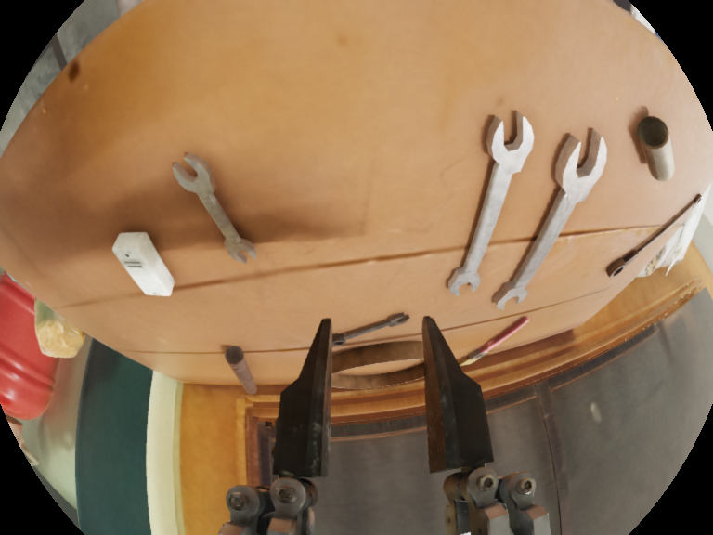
**Which of these is closer to the viewer: the small rectangular box at (143, 259) or the dark metal tube at (239, 366)?**
I'd say the small rectangular box.

**distance from camera to the pink paint brush at (489, 345) (m)?**
It's about 0.324 meters away.

**how much further is the brown ring at (417, 350) than the bright medium spanner at (494, 201) from the cam
I need it in m.**
Roughly 0.156 meters.

**Tell me the distance from the camera to the point at (450, 383). I need it in m.**
It's roughly 0.074 meters from the lens.

**Which object lies further away from the lens, the point at (239, 348) or the point at (289, 407)?**
The point at (239, 348) is farther.

**Range to the dark ring spanner at (616, 267) (m)?**
The camera is 0.185 meters from the dark ring spanner at (616, 267).

**Now determine: the point at (509, 511) or the point at (248, 377), which is farther from the camera?**
The point at (248, 377) is further away.

**what is distance of the point at (454, 442) to the camera
I need it in m.**
Roughly 0.059 meters.

